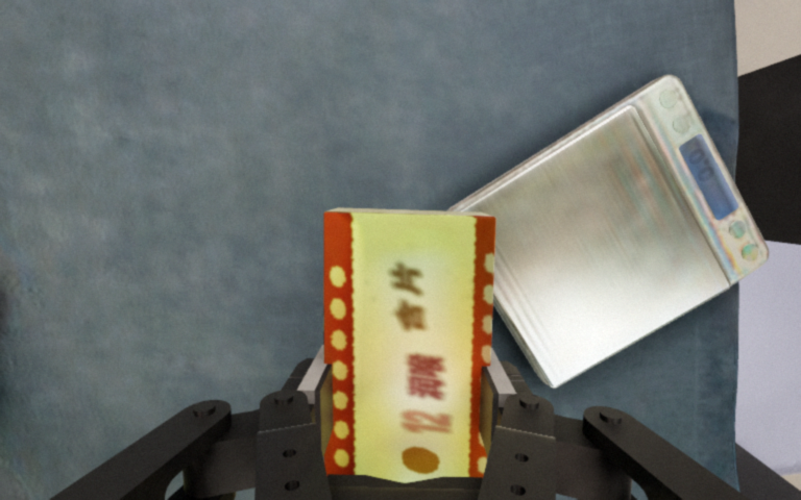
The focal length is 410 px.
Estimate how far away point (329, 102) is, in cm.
20.0
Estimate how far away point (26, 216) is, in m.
0.208
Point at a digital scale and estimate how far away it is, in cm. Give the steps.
Pixel: (576, 293)
Edge pixels: (557, 140), (663, 325)
Span in the image = sqrt((663 - 557)**2 + (325 - 140)**2) = 213 px
True span ~ 10.1 cm
Depth = focal length * true span / span in the image = 410 * 10.1 / 213 = 19.4 cm
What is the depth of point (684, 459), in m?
0.085
